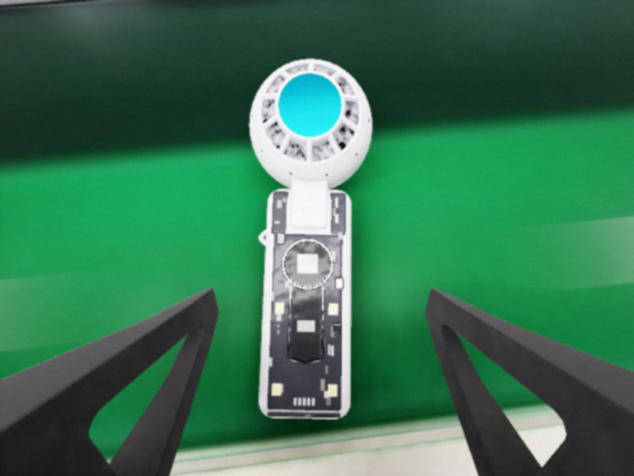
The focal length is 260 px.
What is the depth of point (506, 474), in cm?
7.4
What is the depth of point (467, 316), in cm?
8.4
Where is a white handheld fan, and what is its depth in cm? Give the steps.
Pixel: (310, 105)
Edge pixels: (311, 59), (311, 418)
Size in pixels = 418 − 59 = 359 px
Physical size ≈ 16.1 cm
Depth = focal length × physical size / size in pixels = 260 × 16.1 / 359 = 11.7 cm
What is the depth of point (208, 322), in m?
0.10
